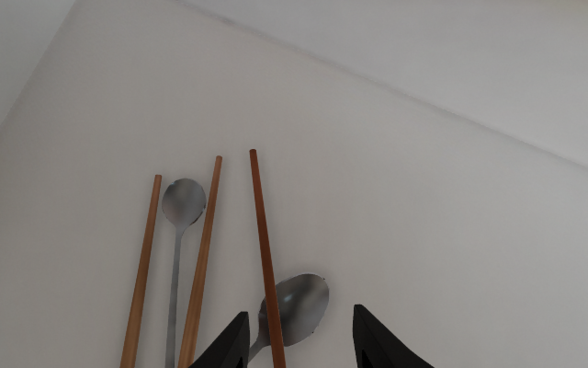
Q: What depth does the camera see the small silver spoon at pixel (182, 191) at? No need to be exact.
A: About 20 cm.
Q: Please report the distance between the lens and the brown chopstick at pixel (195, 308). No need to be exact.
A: About 18 cm.
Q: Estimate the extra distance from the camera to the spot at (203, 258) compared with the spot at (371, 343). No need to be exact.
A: About 11 cm.
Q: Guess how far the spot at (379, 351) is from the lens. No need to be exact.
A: About 7 cm.
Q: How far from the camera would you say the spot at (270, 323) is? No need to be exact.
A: About 17 cm.
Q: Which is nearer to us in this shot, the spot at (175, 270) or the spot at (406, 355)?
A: The spot at (406, 355).
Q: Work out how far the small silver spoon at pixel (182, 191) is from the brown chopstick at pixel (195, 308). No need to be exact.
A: About 8 cm.
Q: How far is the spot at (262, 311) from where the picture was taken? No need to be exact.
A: About 19 cm.
